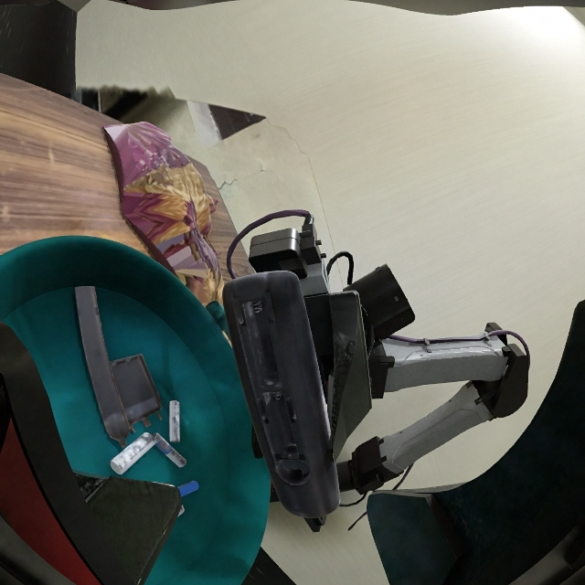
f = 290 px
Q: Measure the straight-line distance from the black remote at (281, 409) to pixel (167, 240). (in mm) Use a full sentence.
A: The actual distance between the black remote at (281, 409) and pixel (167, 240) is close to 296 mm.
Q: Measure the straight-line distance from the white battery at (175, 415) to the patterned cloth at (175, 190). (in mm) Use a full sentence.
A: The actual distance between the white battery at (175, 415) and the patterned cloth at (175, 190) is close to 320 mm.
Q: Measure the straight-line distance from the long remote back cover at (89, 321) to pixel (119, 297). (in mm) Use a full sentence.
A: The actual distance between the long remote back cover at (89, 321) and pixel (119, 297) is close to 60 mm.
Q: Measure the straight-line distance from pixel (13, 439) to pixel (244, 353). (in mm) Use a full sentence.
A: The actual distance between pixel (13, 439) and pixel (244, 353) is close to 151 mm.
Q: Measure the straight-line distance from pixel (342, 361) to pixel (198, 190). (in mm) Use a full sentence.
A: The actual distance between pixel (342, 361) and pixel (198, 190) is close to 399 mm.
